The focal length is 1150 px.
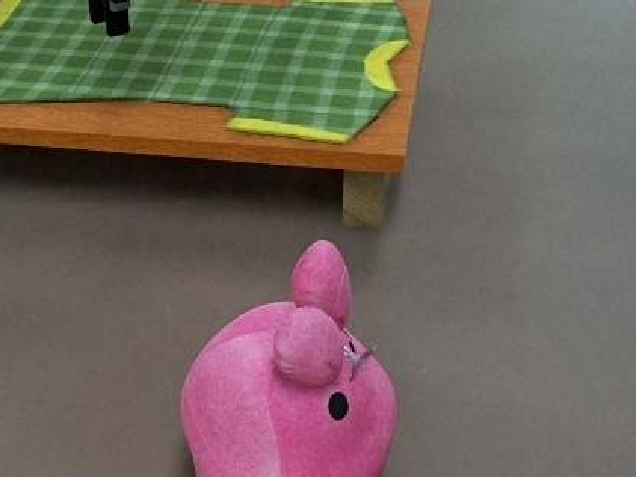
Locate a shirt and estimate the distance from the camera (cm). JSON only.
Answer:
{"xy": [219, 61], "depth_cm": 125.7}

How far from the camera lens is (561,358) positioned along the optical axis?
102.2cm

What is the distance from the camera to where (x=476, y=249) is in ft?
3.780

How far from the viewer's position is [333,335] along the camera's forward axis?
2.528 ft

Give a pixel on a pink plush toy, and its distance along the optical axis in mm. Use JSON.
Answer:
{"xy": [278, 430], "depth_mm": 779}

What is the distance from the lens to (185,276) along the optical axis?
43.76 inches

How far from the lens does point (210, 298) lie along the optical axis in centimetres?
108.5

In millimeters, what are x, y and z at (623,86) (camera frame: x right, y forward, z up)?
(362, 1427, 181)

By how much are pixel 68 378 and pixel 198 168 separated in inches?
14.13

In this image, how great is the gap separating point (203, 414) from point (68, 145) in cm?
43.6

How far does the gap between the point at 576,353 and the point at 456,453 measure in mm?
167

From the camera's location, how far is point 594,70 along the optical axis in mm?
1462

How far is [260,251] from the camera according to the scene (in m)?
1.147

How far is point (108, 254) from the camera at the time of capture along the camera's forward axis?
3.744 feet

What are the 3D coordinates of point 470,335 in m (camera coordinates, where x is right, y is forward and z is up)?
(0.135, 1.045, -0.087)

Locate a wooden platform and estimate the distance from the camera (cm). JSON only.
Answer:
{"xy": [133, 123], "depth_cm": 115.6}
